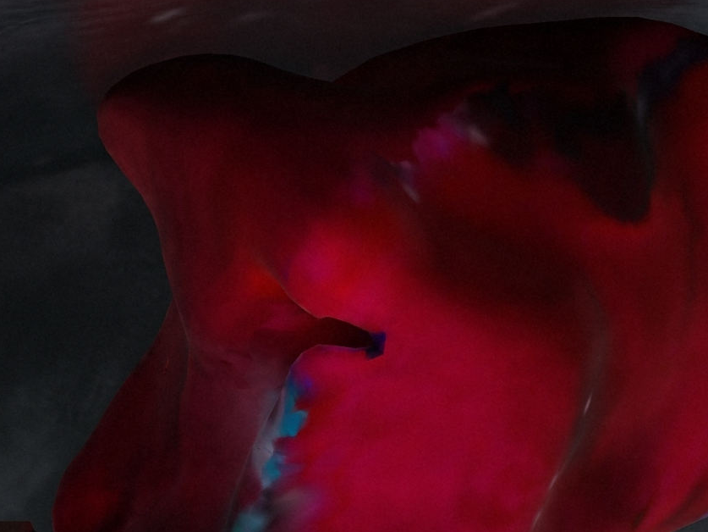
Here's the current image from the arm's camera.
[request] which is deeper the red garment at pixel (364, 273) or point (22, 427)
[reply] That would be point (22, 427).
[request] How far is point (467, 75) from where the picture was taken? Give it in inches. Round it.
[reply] Roughly 5 inches.
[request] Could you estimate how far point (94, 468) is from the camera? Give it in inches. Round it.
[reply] 6 inches from the camera.
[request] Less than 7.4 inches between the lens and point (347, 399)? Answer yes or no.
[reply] Yes
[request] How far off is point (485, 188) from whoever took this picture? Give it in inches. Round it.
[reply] About 4 inches from the camera.
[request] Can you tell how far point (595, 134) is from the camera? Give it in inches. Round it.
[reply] About 5 inches.
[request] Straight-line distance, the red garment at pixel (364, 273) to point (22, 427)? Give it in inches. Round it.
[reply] I get 5 inches.
